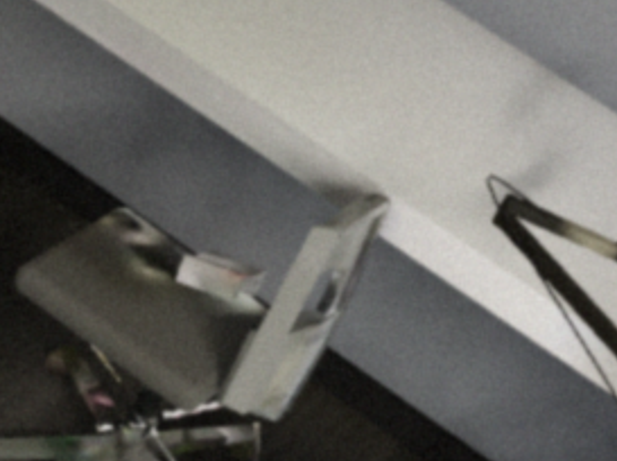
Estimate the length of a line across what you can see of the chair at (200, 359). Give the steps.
Actual size ≈ 52.1 cm
Endpoints: (36, 304), (298, 393)
Apparent size = √((298 - 36)² + (393 - 304)²) = 277 px
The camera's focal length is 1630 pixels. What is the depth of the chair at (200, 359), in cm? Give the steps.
Distance from the camera = focal length × actual size / apparent size = 1630 × 52.1 / 277 = 306.6 cm
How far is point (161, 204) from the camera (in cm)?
410.9
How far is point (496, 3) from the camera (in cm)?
349.9
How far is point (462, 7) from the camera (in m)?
3.538
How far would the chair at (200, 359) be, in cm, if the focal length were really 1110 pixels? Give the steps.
Distance from the camera = focal length × actual size / apparent size = 1110 × 52.1 / 277 = 208.8 cm
